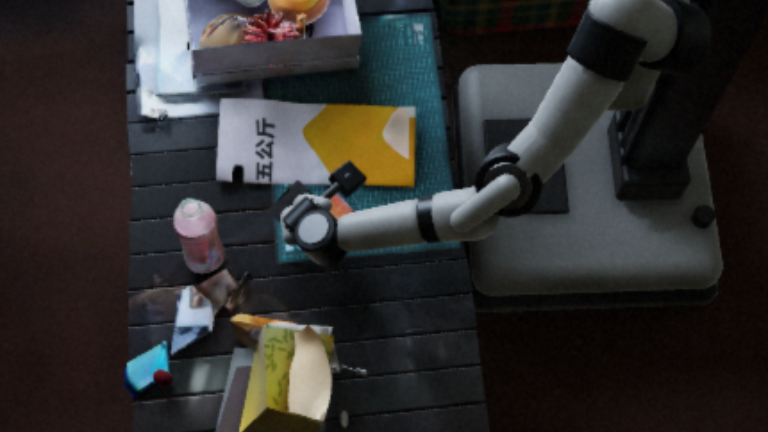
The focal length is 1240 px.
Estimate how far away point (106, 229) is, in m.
2.471
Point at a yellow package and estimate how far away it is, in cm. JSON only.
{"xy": [295, 363], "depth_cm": 173.3}
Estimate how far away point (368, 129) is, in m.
2.061
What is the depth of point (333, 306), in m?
1.948
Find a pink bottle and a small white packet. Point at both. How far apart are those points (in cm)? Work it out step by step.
Pink bottle: at (195, 232), depth ≈ 180.9 cm
Small white packet: at (200, 318), depth ≈ 190.7 cm
Offset in the image plane ≈ 14.0 cm
Depth offset = 190.7 - 180.9 = 9.8 cm
Total distance = √(offset in the image plane² + depth offset²) = √(14.0² + 9.8²) = 17.1 cm
